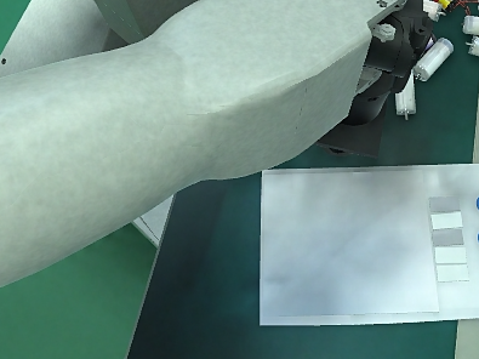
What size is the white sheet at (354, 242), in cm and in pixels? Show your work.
True span ≈ 16.1 cm
Edge pixels: (264, 245), (430, 241)
Span in pixels = √((430 − 264)² + (245 − 241)²) = 166 px
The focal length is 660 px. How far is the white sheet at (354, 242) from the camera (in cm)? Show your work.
Depth = focal length × true span / span in pixels = 660 × 16.1 / 166 = 64.0 cm
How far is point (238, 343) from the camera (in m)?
0.604
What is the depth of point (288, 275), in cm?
62.8
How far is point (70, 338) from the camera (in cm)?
131.2
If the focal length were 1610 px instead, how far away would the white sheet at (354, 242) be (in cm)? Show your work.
Depth = focal length × true span / span in pixels = 1610 × 16.1 / 166 = 156.2 cm
